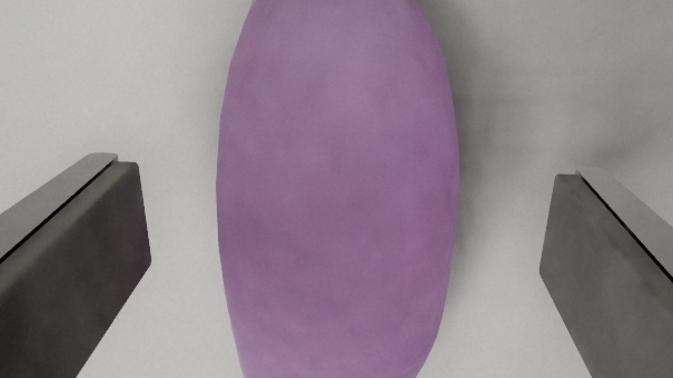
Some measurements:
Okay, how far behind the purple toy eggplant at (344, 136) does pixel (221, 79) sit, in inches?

Approx. 1.5 inches

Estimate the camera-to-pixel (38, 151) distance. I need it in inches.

Approx. 4.7 inches

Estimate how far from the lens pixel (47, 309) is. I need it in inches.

Approx. 2.5 inches

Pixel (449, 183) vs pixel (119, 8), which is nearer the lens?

Pixel (449, 183)

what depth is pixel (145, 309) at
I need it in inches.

Approx. 5.3 inches

